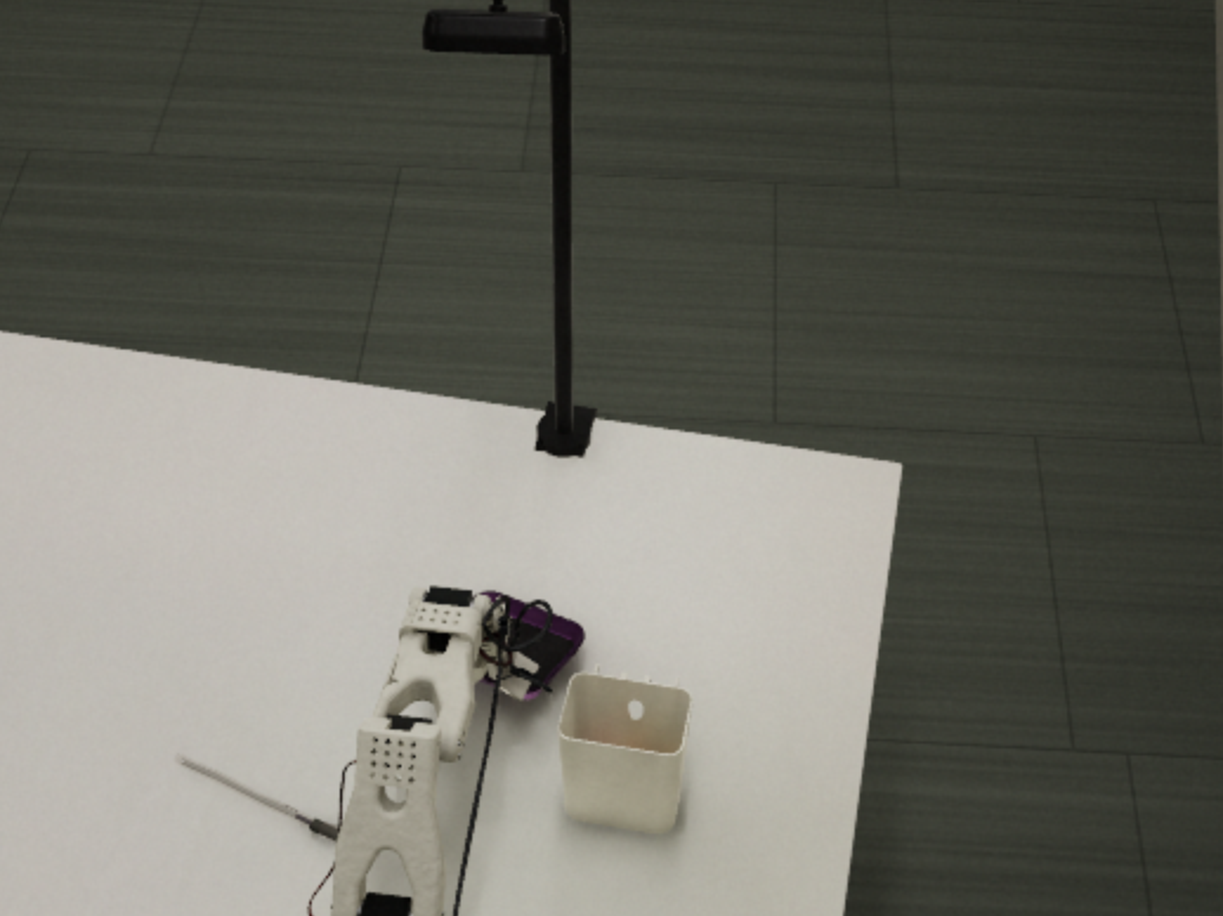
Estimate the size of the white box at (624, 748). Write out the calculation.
Real size ≈ 8.9 cm
Endpoints: (559, 738), (684, 758)
Size in the image = √((684 - 559)² + (758 - 738)²) = 127 px
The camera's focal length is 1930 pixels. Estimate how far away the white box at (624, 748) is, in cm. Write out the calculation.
Depth = focal length × real size / size in the image = 1930 × 8.9 / 127 = 135.3 cm
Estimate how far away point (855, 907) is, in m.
2.217
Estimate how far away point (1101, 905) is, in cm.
222.3
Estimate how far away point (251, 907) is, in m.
1.389
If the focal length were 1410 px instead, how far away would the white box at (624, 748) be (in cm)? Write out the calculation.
Depth = focal length × real size / size in the image = 1410 × 8.9 / 127 = 98.8 cm
